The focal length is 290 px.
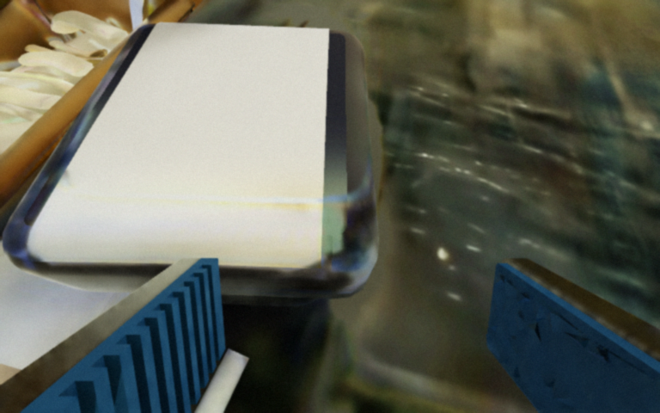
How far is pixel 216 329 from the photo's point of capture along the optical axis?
6.6 cm

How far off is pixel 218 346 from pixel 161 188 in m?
0.074

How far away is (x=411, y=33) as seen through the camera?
372mm

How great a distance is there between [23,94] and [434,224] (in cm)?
46.3

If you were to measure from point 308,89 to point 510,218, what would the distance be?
198mm

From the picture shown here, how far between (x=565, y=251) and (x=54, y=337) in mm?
338

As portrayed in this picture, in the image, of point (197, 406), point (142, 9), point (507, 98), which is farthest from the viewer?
point (142, 9)

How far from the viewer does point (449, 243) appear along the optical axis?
0.741ft

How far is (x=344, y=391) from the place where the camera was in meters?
0.175

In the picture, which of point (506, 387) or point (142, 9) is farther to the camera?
point (142, 9)

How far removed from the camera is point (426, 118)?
29.5 cm

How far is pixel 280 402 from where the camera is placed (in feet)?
0.562

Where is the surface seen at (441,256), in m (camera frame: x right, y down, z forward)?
(0.086, 0.039, 0.220)

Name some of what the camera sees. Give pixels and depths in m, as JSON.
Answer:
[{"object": "white cylinder", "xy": [230, 366], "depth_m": 0.171}]

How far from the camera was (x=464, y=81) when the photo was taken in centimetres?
32.6

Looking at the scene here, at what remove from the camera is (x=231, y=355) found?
0.174m

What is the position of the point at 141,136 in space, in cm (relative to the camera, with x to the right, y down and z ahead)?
(-8.5, -3.1, 12.8)

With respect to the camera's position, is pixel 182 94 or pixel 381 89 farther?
pixel 381 89
